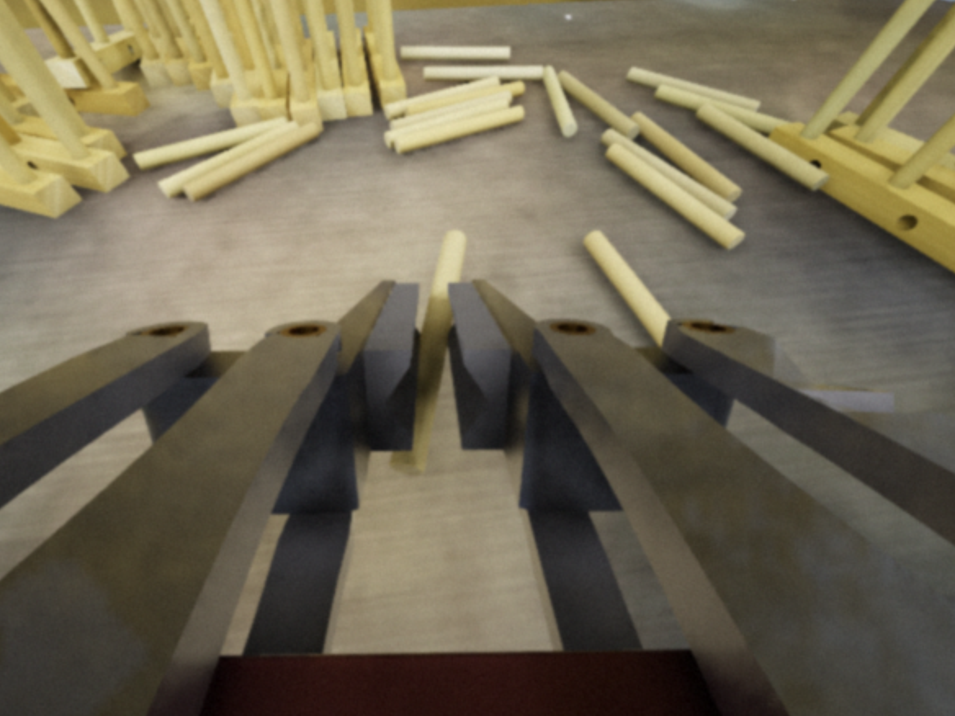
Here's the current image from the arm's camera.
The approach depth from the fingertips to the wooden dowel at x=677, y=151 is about 5 inches.
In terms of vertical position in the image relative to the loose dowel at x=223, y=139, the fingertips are further down.
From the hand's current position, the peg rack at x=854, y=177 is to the right.
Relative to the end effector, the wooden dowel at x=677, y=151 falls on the right.
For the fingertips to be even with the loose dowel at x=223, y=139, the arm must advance 6 inches.
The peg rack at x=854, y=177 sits 8 inches from the camera.
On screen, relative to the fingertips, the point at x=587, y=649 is lower.
